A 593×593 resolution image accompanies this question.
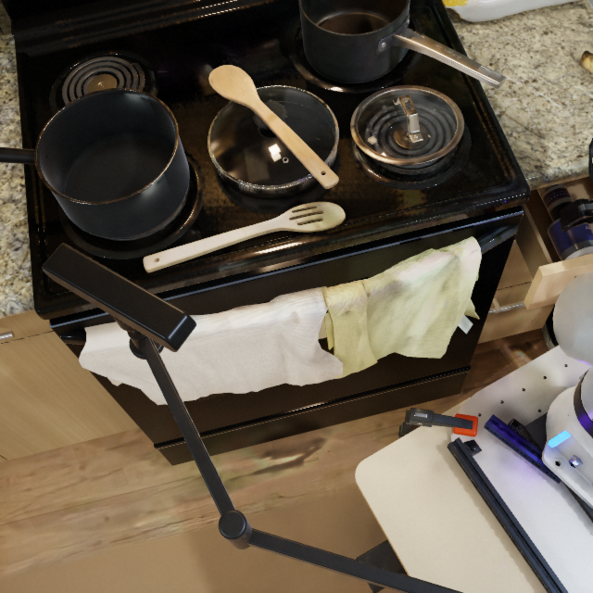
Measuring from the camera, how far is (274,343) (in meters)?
1.19

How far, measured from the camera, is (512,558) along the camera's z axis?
1.03 m

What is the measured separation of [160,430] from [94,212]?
0.69m

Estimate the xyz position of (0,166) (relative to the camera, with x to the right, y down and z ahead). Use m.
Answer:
(-0.516, -0.227, 1.285)

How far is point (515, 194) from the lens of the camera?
110.6 cm

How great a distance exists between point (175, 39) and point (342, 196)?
1.502 feet

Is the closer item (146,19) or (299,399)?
(146,19)

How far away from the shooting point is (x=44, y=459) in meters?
1.92

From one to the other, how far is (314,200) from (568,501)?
0.58m

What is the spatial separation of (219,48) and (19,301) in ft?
1.82

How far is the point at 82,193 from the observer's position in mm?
1154

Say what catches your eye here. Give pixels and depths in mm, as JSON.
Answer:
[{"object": "clear glass lid", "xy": [434, 120], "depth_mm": 1152}, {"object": "saucepan", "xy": [358, 37], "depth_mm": 1122}, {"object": "black pan", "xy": [101, 172], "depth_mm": 1169}, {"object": "wooden spoon", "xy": [243, 88], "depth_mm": 1133}, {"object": "yellow towel", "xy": [405, 317], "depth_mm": 1244}]

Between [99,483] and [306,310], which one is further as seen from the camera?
[99,483]

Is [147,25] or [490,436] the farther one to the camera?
[147,25]

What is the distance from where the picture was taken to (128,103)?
113.2cm

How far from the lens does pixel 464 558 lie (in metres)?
1.04

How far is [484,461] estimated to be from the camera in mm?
1092

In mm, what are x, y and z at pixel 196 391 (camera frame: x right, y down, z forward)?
(-179, 171, 1328)
